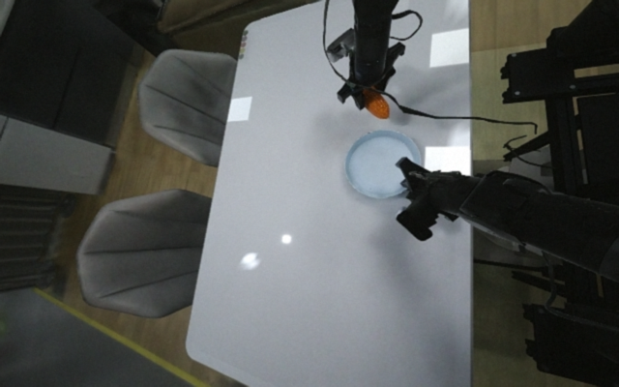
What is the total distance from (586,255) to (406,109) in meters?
0.305

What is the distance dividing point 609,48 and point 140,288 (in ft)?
4.660

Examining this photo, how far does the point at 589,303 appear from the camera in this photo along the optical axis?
15.44 inches

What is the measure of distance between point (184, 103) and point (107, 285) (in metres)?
0.717

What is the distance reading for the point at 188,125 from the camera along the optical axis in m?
0.762

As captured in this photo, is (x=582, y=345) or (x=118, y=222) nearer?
(x=582, y=345)

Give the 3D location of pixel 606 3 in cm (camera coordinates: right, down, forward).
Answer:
(52.2, -33.3, 33.0)

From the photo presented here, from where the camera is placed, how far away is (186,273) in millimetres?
822

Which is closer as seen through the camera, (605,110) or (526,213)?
(526,213)

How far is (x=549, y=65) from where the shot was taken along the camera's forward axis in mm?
430

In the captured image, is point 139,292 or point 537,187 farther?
point 139,292

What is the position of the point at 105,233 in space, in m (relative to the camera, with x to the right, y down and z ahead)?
(-0.717, 0.141, 0.662)

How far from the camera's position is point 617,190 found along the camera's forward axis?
353 millimetres

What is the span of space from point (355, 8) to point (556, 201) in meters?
0.319

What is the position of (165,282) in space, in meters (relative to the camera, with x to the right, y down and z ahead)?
(-0.569, 0.354, 0.744)

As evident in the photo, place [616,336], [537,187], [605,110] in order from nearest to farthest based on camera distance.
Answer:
1. [537,187]
2. [616,336]
3. [605,110]

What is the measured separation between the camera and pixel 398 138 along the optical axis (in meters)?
0.482

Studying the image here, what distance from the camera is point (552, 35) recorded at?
1.381ft

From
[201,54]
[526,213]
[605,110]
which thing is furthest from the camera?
[201,54]

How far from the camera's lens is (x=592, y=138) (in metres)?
0.424

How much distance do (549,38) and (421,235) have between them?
0.567 metres

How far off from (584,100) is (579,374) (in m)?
0.581

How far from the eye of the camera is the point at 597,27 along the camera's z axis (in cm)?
35.1
